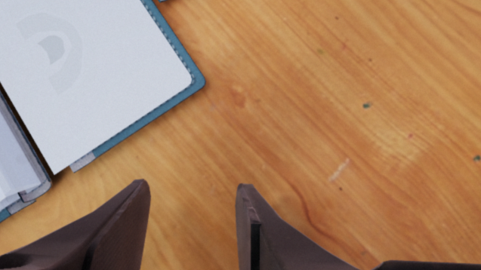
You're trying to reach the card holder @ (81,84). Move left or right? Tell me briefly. Left.
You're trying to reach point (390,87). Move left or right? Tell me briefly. Right.
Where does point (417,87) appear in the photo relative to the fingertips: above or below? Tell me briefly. In the photo, point (417,87) is above the fingertips.
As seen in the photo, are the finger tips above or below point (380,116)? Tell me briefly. In the photo, the finger tips are below point (380,116).
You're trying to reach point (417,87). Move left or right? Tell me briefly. Right.
